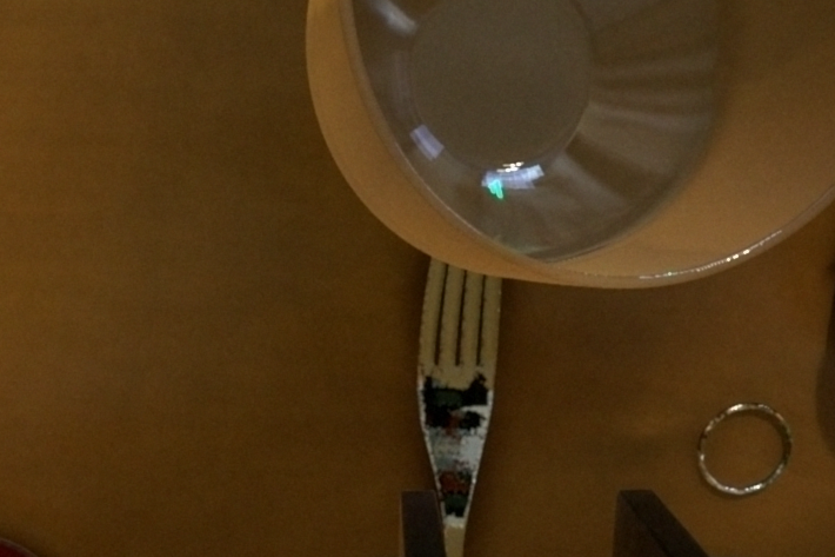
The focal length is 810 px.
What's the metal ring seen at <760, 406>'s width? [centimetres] 2.8
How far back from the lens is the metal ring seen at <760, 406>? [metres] 0.233
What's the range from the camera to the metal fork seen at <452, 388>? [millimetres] 225
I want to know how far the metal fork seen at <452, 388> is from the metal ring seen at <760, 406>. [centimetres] 8.9
